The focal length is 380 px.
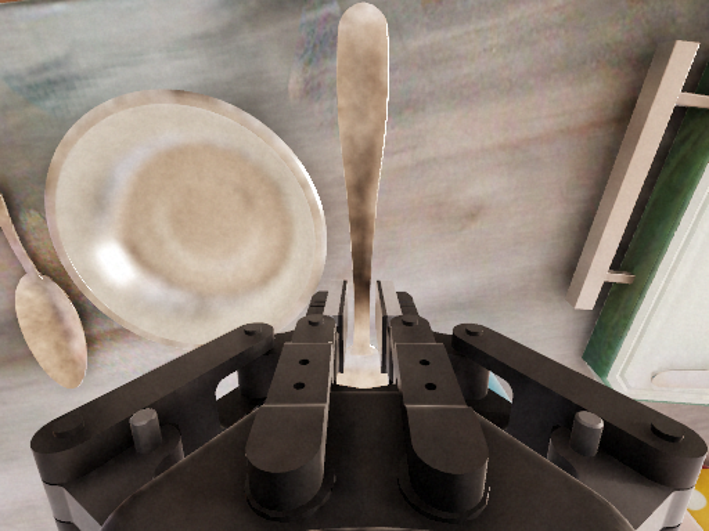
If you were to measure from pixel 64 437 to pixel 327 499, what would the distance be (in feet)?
0.171

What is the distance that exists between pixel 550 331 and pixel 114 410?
272 mm

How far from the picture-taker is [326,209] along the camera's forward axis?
23.4cm

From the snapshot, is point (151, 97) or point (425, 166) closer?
point (151, 97)

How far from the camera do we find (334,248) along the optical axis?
0.244 meters

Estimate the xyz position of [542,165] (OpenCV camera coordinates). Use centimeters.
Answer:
(11.1, -5.9, 22.6)

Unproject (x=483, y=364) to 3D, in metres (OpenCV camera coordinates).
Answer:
(0.035, 0.026, 0.102)

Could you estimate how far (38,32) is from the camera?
19.3 centimetres

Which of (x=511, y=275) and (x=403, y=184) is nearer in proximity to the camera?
(x=403, y=184)

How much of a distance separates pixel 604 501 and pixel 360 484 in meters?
0.039

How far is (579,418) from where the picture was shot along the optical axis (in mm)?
77

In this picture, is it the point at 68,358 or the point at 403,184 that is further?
the point at 68,358

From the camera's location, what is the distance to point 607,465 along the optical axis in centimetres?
7.5

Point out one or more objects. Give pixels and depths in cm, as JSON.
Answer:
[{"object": "metal spoon", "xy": [45, 317], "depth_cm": 25.6}, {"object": "green rectangular slab", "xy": [668, 285], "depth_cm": 22.6}, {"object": "round plate", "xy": [159, 215], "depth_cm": 23.0}]

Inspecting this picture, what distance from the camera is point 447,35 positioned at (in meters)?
0.198

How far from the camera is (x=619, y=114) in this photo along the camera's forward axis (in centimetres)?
21.5

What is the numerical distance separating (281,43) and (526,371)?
19.3 centimetres

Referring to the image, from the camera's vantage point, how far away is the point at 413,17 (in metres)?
0.194
